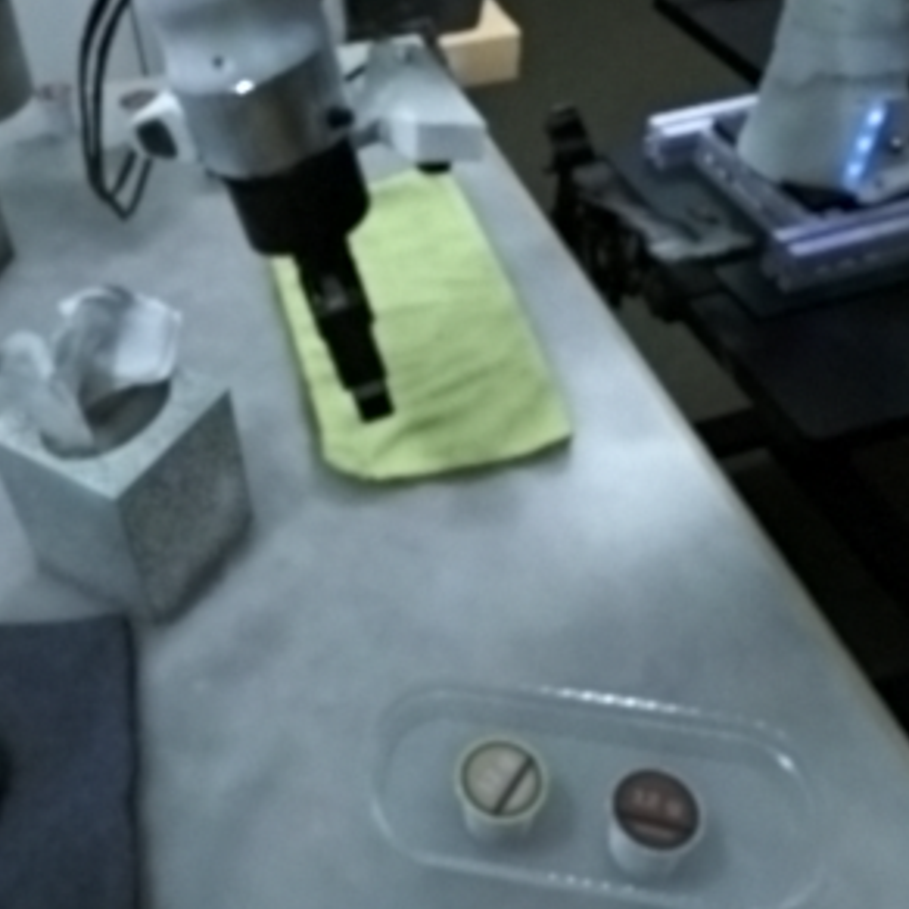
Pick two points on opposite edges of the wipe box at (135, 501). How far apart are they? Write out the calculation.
Physical span ≈ 15.4 cm
Edge pixels: (22, 529), (245, 475)
Span in pixels = sqrt((245 - 22)^2 + (529 - 475)^2) = 229 px
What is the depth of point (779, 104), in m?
0.953
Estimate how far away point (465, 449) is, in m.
0.792
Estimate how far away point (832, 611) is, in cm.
157.7
